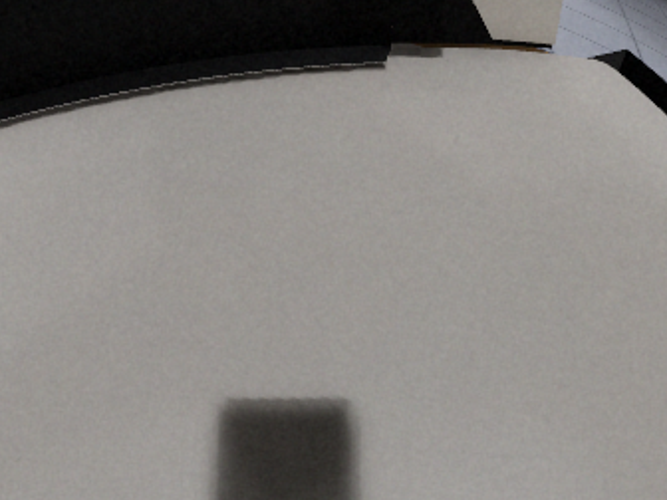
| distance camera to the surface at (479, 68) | 0.204 m |
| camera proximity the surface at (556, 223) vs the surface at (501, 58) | the surface at (556, 223) |
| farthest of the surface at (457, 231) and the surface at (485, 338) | the surface at (457, 231) |
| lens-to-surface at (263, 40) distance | 0.180 m |
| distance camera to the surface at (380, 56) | 0.190 m |
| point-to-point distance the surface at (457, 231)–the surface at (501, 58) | 0.133 m |
